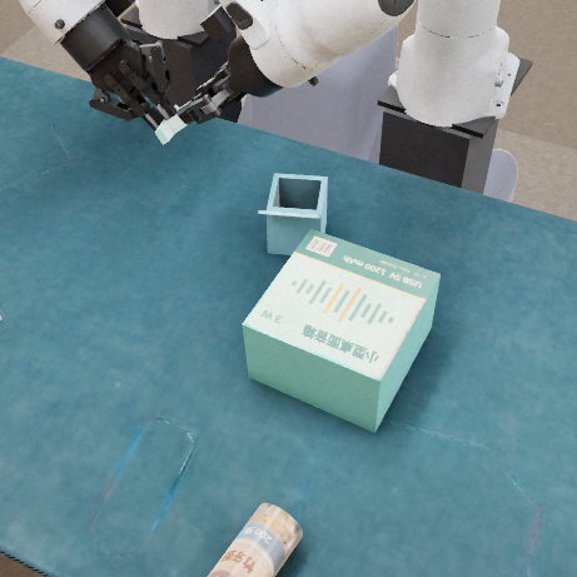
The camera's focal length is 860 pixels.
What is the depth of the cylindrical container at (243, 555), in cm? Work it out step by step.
True size ≈ 5.0 cm
Edges: (234, 542), (276, 573)
Apparent size = √((276 − 234)² + (573 − 542)²) = 52 px
Distance from the camera = focal length × true size / apparent size = 860 × 5.0 / 52 = 82.7 cm
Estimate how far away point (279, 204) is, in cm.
114.2
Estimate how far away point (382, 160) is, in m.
1.380
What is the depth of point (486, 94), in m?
1.245
